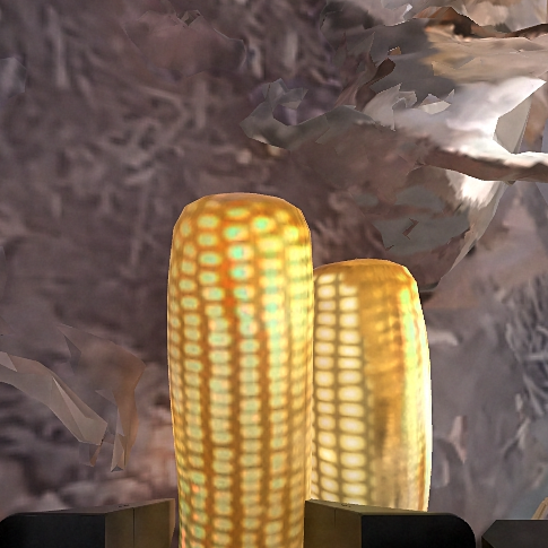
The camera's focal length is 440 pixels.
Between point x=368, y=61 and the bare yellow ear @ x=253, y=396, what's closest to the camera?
That's the bare yellow ear @ x=253, y=396.
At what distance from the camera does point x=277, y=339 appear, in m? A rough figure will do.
Maybe 0.15 m.
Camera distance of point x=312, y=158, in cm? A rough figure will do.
Around 22 cm.
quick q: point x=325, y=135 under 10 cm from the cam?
no
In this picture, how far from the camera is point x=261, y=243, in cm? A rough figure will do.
14 cm.
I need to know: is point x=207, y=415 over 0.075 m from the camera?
yes
